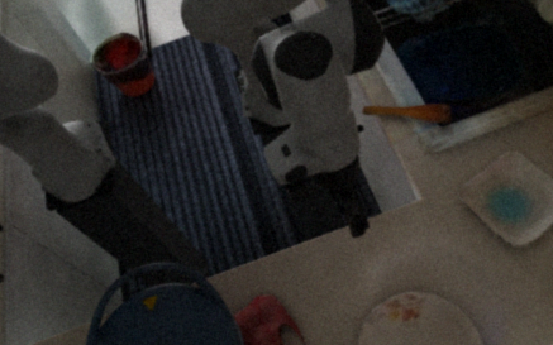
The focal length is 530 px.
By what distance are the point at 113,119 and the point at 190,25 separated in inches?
63.90

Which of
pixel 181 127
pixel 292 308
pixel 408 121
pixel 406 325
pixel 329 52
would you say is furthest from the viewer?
pixel 181 127

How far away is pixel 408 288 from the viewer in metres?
1.018

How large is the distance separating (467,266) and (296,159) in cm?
49.8

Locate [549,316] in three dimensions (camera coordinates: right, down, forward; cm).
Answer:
(48.0, 25.2, 94.4)

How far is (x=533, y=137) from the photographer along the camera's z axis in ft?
3.667

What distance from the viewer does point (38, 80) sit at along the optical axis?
3.205 feet

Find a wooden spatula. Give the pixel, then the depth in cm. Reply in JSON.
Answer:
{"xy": [429, 116], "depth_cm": 118.1}

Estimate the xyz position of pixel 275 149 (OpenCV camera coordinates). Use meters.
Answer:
(-0.002, -0.032, 0.732)

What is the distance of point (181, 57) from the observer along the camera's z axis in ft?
8.504

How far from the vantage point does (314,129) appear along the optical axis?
65.4 cm

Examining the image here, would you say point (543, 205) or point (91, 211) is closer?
point (543, 205)

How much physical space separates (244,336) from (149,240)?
1.950ft

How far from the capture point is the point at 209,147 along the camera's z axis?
228.8 cm

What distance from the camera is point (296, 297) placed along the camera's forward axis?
1.054m

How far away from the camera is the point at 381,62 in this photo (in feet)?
4.246

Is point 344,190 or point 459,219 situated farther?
point 459,219

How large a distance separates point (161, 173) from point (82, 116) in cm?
39.2

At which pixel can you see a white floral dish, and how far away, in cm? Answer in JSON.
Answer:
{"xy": [416, 338], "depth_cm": 96.7}
